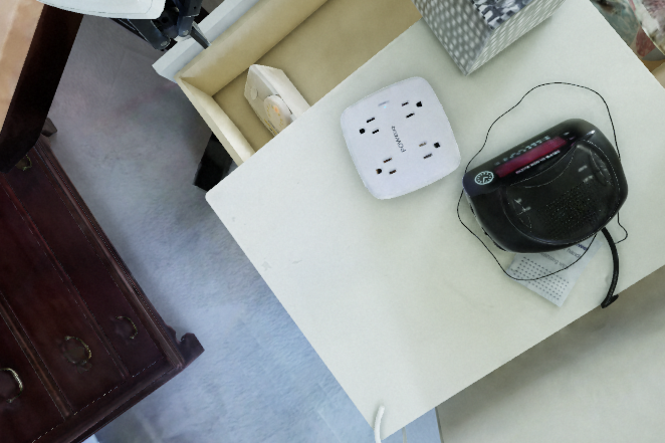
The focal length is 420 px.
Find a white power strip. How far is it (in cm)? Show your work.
Position in the image: (393, 136)
Opposite edges: (379, 90), (420, 187)
Size in pixels = sqrt((420 - 379)^2 + (187 - 90)^2) = 105 px
Actual size ≈ 10.8 cm
Distance = focal length * actual size / size in pixels = 420 * 10.8 / 105 = 43.2 cm
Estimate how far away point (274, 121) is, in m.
0.622
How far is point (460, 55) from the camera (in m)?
0.424
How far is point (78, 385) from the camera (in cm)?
85.7
